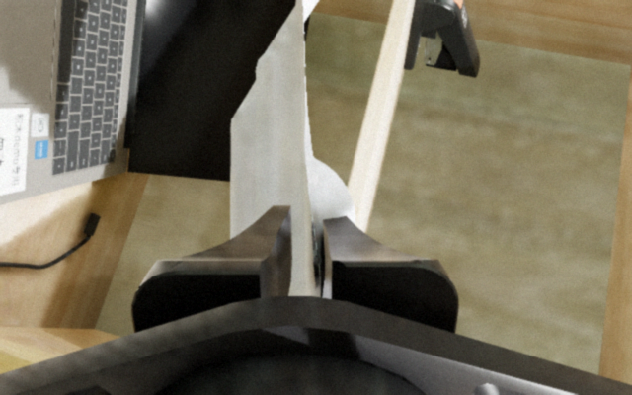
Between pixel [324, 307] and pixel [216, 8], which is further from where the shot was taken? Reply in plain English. I think pixel [216, 8].
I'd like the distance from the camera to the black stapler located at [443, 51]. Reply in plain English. Depth: 23.2 inches.
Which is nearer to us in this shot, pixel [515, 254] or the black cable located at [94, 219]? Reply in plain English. The black cable located at [94, 219], by the look of it.
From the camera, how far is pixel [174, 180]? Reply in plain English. About 32.9 inches from the camera.
